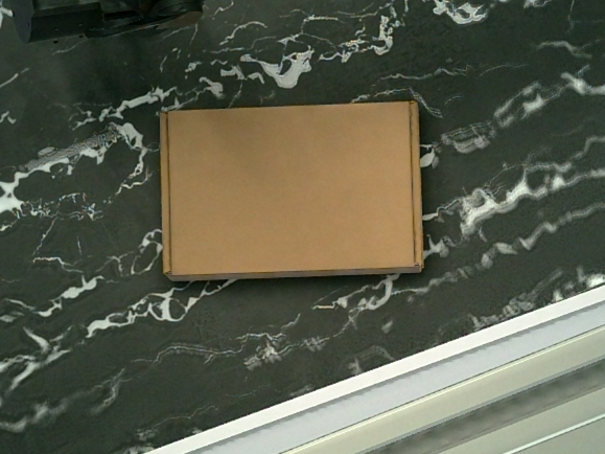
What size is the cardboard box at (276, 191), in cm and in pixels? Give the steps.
Actual span ≈ 20.7 cm
Edge pixels: (161, 196), (421, 186)
Span in the image = √((421 - 161)² + (196 - 186)²) = 260 px
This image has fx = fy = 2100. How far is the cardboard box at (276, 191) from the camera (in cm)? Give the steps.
Distance = focal length × actual span / span in the image = 2100 × 20.7 / 260 = 167.2 cm
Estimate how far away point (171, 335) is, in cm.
169.1
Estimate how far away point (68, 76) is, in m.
1.718
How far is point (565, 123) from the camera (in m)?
1.692
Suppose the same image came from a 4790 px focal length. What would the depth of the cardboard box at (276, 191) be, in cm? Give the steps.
Distance = focal length × actual span / span in the image = 4790 × 20.7 / 260 = 381.4 cm
